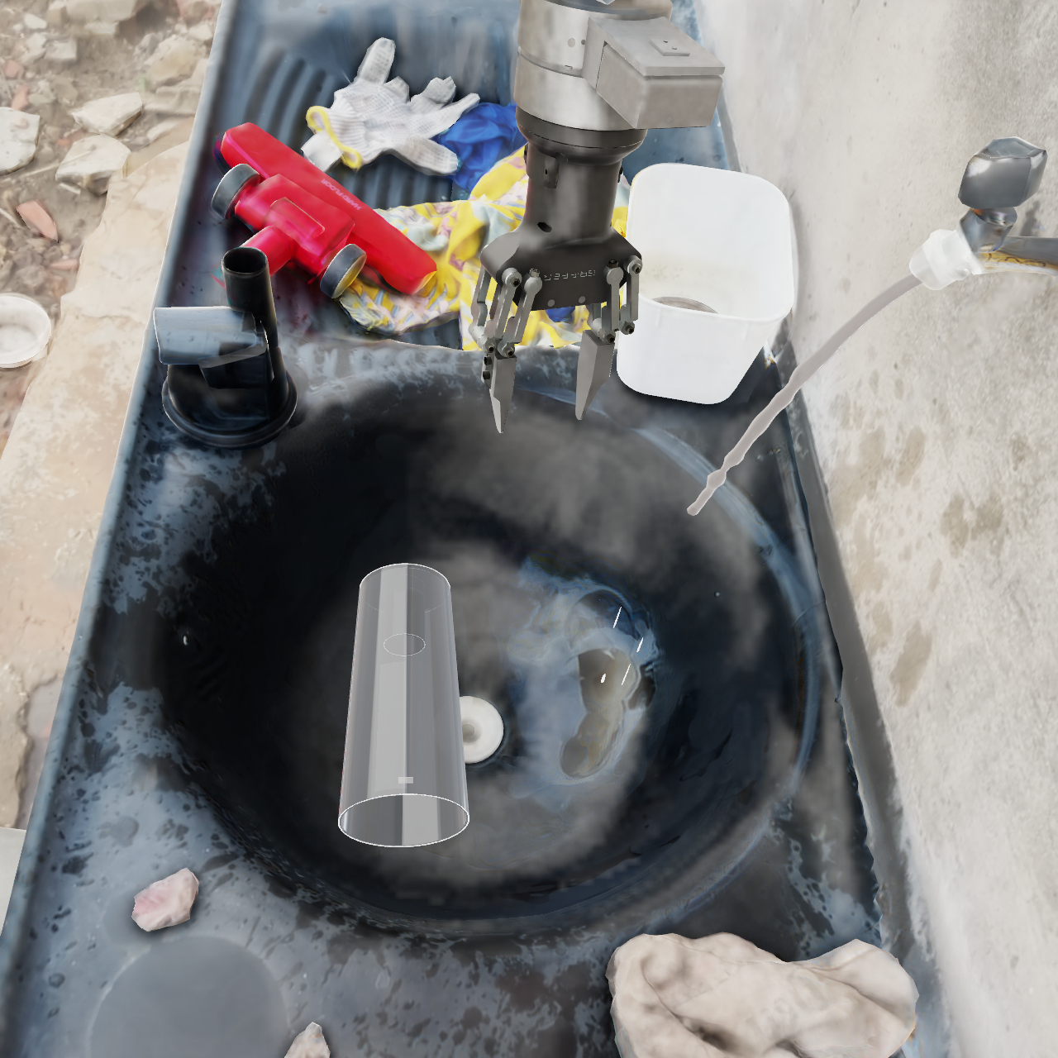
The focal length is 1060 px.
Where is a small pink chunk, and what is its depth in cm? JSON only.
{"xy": [166, 897], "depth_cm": 58.7}
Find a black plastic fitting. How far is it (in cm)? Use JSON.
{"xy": [223, 407], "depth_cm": 76.7}
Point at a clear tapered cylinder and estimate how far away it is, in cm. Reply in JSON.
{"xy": [412, 789], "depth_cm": 73.0}
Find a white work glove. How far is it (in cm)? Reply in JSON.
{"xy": [378, 105], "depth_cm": 112.0}
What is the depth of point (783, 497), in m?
0.806
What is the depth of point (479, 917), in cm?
70.9
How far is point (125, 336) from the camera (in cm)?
204.4
